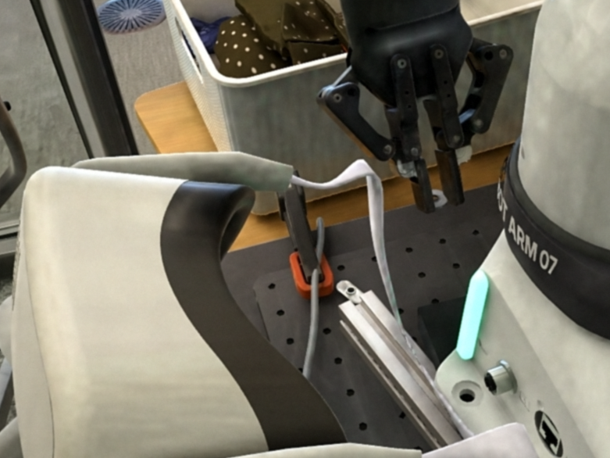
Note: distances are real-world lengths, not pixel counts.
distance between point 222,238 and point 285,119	27.5 cm.
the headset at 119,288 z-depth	32.2 cm.
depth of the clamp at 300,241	58.4 cm.
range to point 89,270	32.4 cm.
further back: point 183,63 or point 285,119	Point 183,63.
